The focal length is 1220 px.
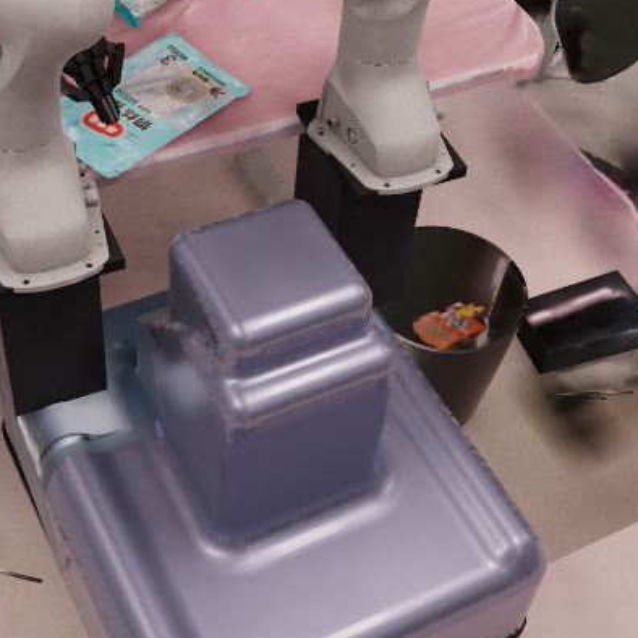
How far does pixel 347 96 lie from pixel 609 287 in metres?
1.05

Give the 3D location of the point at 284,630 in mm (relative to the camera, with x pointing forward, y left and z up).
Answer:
(1630, 46, -415)

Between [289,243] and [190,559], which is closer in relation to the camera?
[289,243]

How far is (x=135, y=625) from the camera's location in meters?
1.60

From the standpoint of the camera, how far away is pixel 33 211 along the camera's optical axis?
147.1cm

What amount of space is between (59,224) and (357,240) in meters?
0.52

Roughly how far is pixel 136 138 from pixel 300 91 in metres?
0.26

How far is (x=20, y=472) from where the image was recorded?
1989 mm

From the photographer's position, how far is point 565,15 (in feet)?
8.16

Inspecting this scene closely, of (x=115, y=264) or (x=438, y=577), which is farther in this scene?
(x=438, y=577)

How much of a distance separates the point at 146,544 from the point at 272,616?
202mm

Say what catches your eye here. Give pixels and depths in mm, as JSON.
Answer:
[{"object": "glossy black container", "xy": [601, 308], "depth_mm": 2473}]

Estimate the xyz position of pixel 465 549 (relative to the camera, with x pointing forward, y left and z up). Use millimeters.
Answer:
(1734, -208, -327)

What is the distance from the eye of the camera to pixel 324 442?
1.62 m

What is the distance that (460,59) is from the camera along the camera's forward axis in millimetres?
1889

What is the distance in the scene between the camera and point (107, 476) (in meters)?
1.75

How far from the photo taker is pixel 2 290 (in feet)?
4.88
